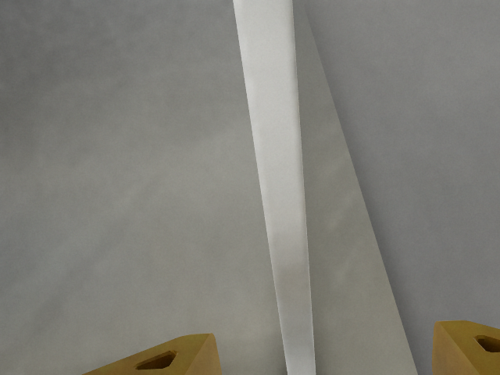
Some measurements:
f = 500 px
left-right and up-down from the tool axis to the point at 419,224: Right 50 millimetres; down 50 millimetres.
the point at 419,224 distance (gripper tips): 140 millimetres.
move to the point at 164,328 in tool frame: Left 48 millimetres; down 46 millimetres; forward 54 millimetres.
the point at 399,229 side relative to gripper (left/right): Right.
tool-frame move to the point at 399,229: Right 41 millimetres; down 51 millimetres; forward 119 millimetres.
